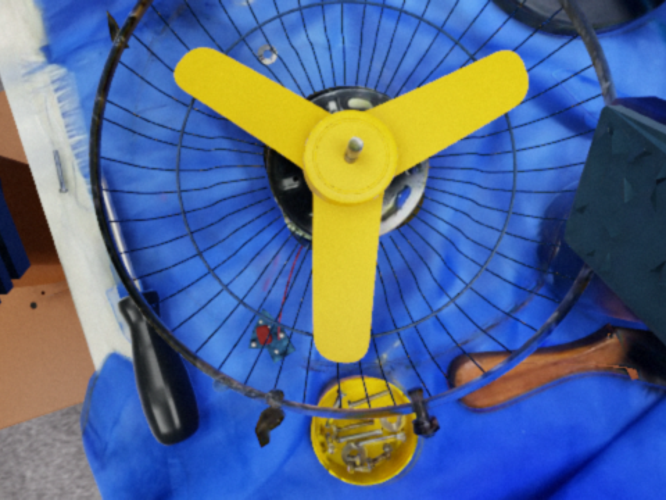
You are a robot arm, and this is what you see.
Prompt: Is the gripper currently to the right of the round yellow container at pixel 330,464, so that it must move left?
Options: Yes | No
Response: No

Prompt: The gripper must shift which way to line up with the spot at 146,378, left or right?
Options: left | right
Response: left

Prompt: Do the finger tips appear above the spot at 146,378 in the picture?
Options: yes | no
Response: yes

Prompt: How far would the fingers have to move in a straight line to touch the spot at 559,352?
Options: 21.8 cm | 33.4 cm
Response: 33.4 cm

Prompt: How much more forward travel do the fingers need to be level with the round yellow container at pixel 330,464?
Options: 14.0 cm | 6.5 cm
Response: 14.0 cm

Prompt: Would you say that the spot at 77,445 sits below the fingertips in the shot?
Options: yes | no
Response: yes

